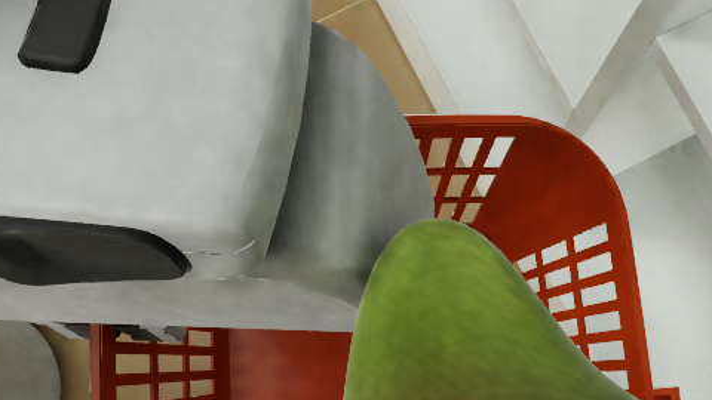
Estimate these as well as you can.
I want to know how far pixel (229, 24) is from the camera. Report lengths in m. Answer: Close to 0.135 m.
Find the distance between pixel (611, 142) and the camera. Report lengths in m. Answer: Approximately 0.494 m.
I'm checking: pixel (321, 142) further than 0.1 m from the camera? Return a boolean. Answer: true
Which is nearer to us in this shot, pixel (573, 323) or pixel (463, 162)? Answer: It looks like pixel (573, 323) is nearer.
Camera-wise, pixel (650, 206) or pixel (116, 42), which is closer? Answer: Pixel (116, 42) sits closer.
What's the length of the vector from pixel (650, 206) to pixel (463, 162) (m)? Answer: Looks like 0.177 m.
